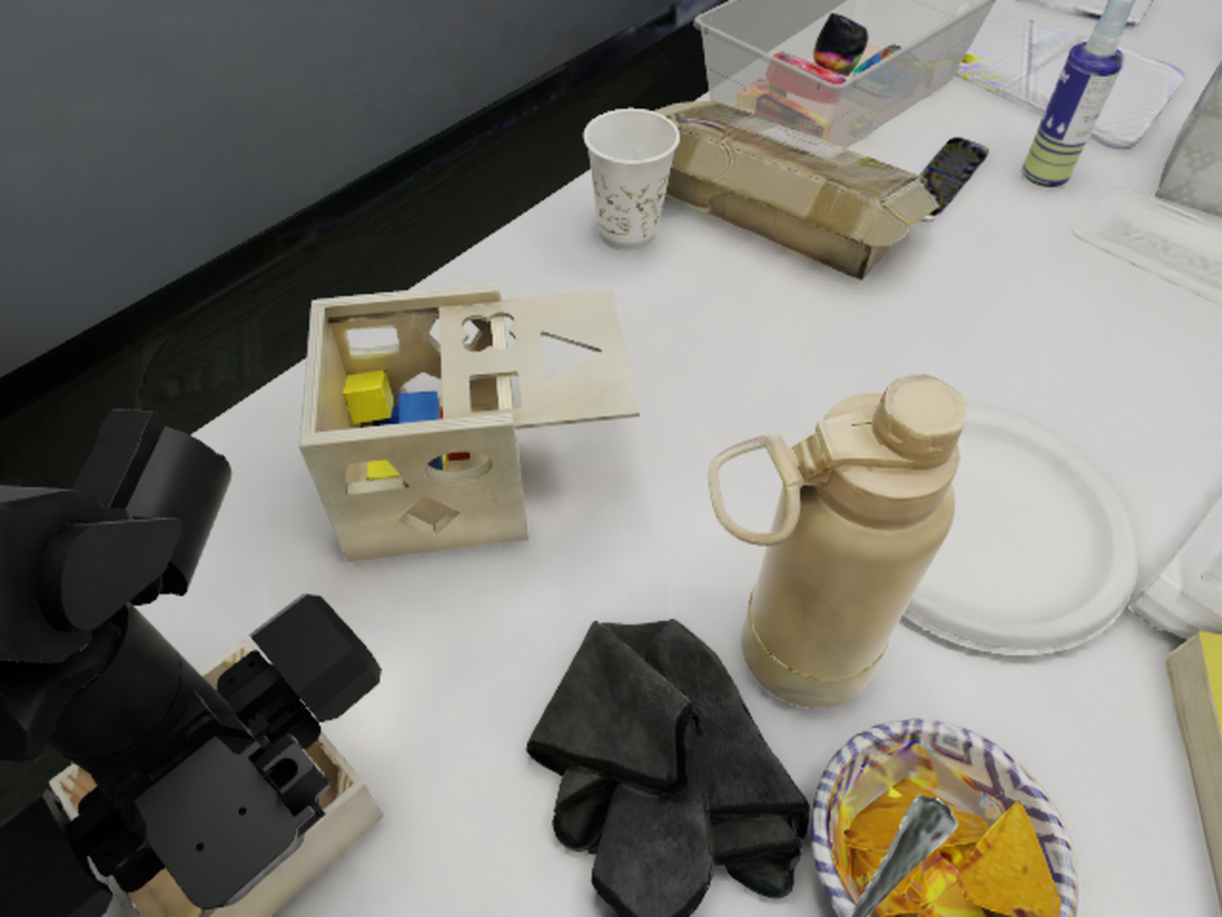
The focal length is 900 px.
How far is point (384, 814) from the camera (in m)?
0.568
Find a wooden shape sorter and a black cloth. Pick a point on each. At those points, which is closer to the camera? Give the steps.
Wooden shape sorter: pixel (428, 524), depth ≈ 67.4 cm
Black cloth: pixel (673, 767), depth ≈ 53.6 cm
Depths: 53.6 < 67.4
Closer: black cloth
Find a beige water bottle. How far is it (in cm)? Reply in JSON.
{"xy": [839, 621], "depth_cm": 51.1}
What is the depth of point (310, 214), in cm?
206.3
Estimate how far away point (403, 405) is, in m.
0.677
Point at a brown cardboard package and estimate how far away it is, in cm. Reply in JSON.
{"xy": [852, 188], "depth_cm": 83.6}
